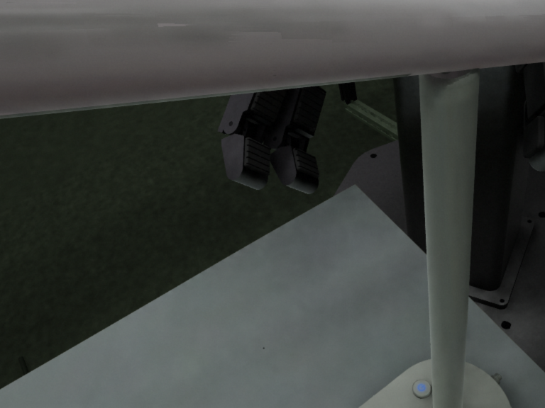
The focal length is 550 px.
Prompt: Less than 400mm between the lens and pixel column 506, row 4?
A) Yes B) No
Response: A)

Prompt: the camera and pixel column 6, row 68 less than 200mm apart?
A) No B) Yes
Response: B)

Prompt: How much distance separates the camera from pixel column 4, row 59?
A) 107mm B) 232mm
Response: A)

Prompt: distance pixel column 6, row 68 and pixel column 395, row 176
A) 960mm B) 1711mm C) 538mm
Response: A)

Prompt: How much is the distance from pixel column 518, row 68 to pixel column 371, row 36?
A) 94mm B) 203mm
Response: B)

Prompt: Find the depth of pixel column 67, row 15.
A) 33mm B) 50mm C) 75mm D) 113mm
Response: D)

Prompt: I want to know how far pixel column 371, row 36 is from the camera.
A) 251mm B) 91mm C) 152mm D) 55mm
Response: C)

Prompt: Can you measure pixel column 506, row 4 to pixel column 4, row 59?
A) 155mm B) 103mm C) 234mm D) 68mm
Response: A)

